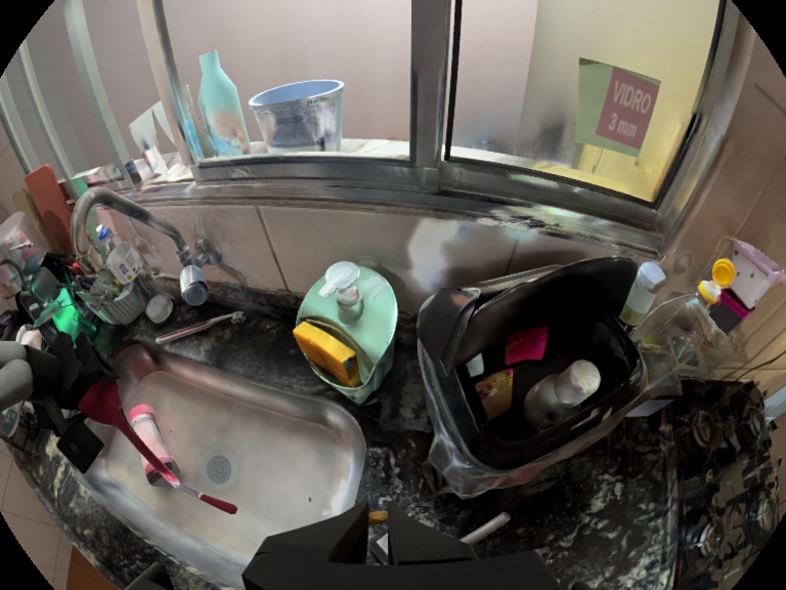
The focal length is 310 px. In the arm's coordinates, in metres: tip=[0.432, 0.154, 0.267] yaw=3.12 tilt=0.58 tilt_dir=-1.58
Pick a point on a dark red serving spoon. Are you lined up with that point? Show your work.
Dark red serving spoon: pixel (93, 402)
Where the gripper would land: (389, 507)
Offset right in the image ~ -0.383 m
Offset up in the image ~ 0.053 m
Image right, in the arm's axes = (cos(yaw), sin(yaw)) = (cos(3.12), sin(3.12)) = (-1.000, 0.022)
Image up, in the arm's axes = (-sin(yaw), cos(yaw)) = (-0.022, -1.000)
Move = offset right * image right + offset up * image up = -0.383 * (-1.000, 0.022) + 0.053 * (-0.022, -1.000) = (0.382, -0.061) m
Target = tip + move = (0.432, 0.154) + (0.382, -0.061) = (0.814, 0.093) m
Length of the move = sqrt(0.382**2 + (-0.061)**2) = 0.387 m
Lined up (within 0.02 m)? 0.387 >= 0.02, so no
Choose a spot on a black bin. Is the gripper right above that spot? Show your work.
Black bin: pixel (510, 457)
Where the gripper would land: (389, 507)
Offset right in the image ~ 0.085 m
Offset up in the image ~ 0.031 m
Image right, in the arm's axes = (cos(yaw), sin(yaw)) = (cos(3.12), sin(3.12)) = (-1.000, 0.022)
Image up, in the arm's axes = (-sin(yaw), cos(yaw)) = (-0.022, -1.000)
Move = offset right * image right + offset up * image up = 0.085 * (-1.000, 0.022) + 0.031 * (-0.022, -1.000) = (-0.086, -0.029) m
Target = tip + move = (0.432, 0.154) + (-0.086, -0.029) = (0.346, 0.125) m
Length of the move = sqrt((-0.086)**2 + (-0.029)**2) = 0.091 m
Lined up (within 0.02 m)? 0.091 >= 0.02, so no
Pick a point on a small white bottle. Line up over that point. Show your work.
Small white bottle: pixel (553, 396)
Where the gripper would land: (389, 507)
Offset right in the image ~ 0.144 m
Offset up in the image ~ 0.081 m
Image right, in the arm's axes = (cos(yaw), sin(yaw)) = (cos(3.12), sin(3.12)) = (-1.000, 0.022)
Image up, in the arm's axes = (-sin(yaw), cos(yaw)) = (-0.022, -1.000)
Move = offset right * image right + offset up * image up = 0.144 * (-1.000, 0.022) + 0.081 * (-0.022, -1.000) = (-0.146, -0.078) m
Target = tip + move = (0.432, 0.154) + (-0.146, -0.078) = (0.286, 0.076) m
Length of the move = sqrt((-0.146)**2 + (-0.078)**2) = 0.166 m
Lined up to begin with (within 0.02 m)? 0.166 >= 0.02, so no
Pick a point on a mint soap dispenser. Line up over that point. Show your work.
Mint soap dispenser: pixel (342, 303)
Where the gripper would land: (389, 507)
Offset right in the image ~ -0.045 m
Offset up in the image ~ 0.192 m
Image right, in the arm's axes = (cos(yaw), sin(yaw)) = (cos(3.12), sin(3.12)) = (-1.000, 0.022)
Image up, in the arm's axes = (-sin(yaw), cos(yaw)) = (-0.022, -1.000)
Move = offset right * image right + offset up * image up = -0.045 * (-1.000, 0.022) + 0.192 * (-0.022, -1.000) = (0.041, -0.193) m
Target = tip + move = (0.432, 0.154) + (0.041, -0.193) = (0.473, -0.039) m
Length of the move = sqrt(0.041**2 + (-0.193)**2) = 0.197 m
Lined up to begin with (within 0.02 m)? 0.197 >= 0.02, so no
